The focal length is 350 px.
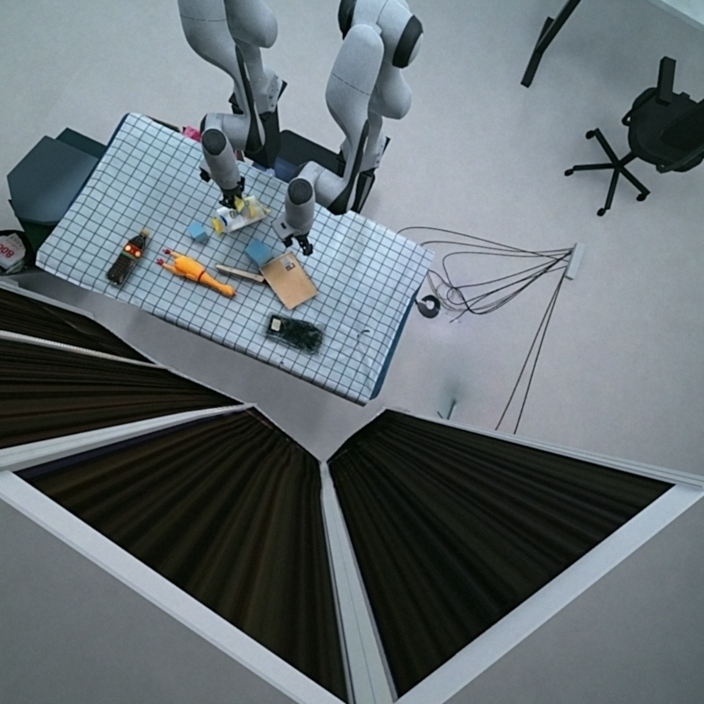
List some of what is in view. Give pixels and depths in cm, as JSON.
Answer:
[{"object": "white package", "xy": [230, 221], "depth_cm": 135.2}, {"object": "folding screen", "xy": [226, 522], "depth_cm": 55.1}, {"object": "orange rubber chicken", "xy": [199, 274], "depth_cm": 131.8}, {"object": "cola bottle", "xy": [139, 243], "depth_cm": 129.4}, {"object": "black package", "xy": [304, 341], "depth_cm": 136.5}, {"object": "brown spiral notebook", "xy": [289, 273], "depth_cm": 139.6}]

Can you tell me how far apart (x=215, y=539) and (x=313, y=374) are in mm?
910

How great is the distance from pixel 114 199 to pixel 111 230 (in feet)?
0.408

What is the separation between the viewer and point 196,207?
1389mm

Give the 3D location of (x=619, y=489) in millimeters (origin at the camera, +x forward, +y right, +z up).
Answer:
(485, 374, -193)

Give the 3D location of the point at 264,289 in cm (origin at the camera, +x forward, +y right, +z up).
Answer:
(139.1, -35.2, 25.0)

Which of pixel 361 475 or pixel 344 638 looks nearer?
pixel 344 638

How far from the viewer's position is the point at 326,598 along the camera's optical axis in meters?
0.535

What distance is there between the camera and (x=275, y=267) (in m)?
1.390

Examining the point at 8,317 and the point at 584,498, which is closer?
the point at 584,498

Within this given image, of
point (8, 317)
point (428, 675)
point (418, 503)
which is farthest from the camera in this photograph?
point (8, 317)

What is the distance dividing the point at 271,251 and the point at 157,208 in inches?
18.36

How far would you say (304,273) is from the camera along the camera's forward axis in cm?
140.8

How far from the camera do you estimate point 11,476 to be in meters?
0.336

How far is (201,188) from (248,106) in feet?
1.662

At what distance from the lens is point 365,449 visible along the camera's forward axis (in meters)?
1.424

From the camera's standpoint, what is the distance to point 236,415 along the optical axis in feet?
4.527

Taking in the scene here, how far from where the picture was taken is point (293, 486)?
989 mm
